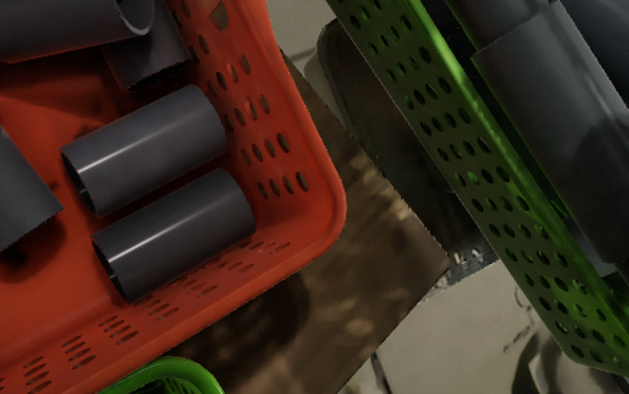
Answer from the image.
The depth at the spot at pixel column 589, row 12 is 29.9 centimetres.
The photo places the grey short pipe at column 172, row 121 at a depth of 29.8 centimetres.
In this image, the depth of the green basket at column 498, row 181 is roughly 33.2 centimetres.
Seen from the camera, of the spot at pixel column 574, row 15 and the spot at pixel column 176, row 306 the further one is the spot at pixel column 574, row 15.
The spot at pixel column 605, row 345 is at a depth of 34.8 centimetres.
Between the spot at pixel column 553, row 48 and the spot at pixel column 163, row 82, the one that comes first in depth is the spot at pixel column 553, row 48.
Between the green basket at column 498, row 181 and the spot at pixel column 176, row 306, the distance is 15.0 centimetres.
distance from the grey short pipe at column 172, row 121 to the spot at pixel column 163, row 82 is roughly 3.7 centimetres
